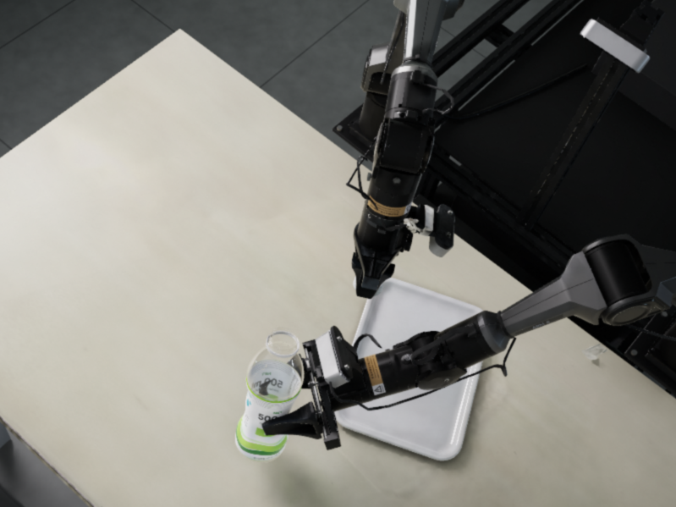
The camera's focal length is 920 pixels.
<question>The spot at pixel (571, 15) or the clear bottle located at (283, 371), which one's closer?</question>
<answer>clear bottle located at (283, 371)</answer>
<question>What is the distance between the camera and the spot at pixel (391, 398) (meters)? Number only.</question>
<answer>1.36</answer>
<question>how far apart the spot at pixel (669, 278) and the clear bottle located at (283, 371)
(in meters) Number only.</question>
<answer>0.48</answer>
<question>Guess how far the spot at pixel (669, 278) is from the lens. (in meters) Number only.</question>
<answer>1.11</answer>
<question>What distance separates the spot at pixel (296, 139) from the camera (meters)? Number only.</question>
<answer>1.58</answer>
